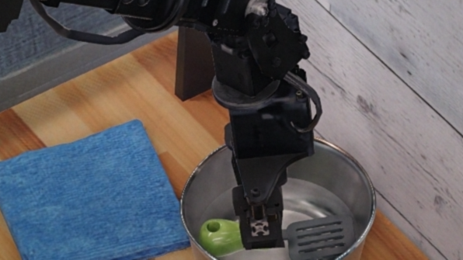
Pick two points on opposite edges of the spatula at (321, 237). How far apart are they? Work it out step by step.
Actual size ≈ 4.1 cm
Edge pixels: (287, 244), (354, 232)
Size in pixels = sqrt((354 - 287)^2 + (244 - 232)^2) = 68 px
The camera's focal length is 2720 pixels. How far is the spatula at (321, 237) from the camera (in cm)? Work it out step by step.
Depth = focal length * actual size / size in pixels = 2720 * 4.1 / 68 = 164.0 cm
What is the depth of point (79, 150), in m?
1.688
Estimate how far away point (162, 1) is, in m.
1.427
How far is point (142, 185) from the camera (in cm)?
166.5
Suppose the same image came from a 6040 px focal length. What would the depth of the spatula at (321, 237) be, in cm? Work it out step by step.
Depth = focal length * actual size / size in pixels = 6040 * 4.1 / 68 = 364.2 cm
